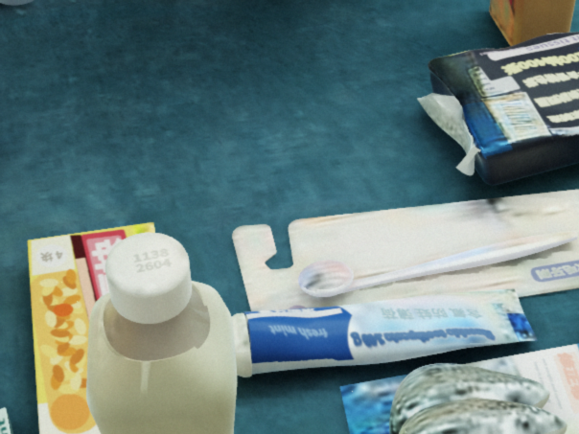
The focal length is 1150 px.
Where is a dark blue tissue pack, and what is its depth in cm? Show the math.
Position in the image: (556, 124)
Endpoints: (534, 37), (569, 165)
Apparent size = sqrt((569 - 534)^2 + (165 - 37)^2) = 133 px
Real size: about 9.4 cm
Distance from the camera = focal length * real size / apparent size = 1150 * 9.4 / 133 = 81.3 cm
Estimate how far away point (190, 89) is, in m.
0.803
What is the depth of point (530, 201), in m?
0.756
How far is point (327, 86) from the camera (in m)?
0.815
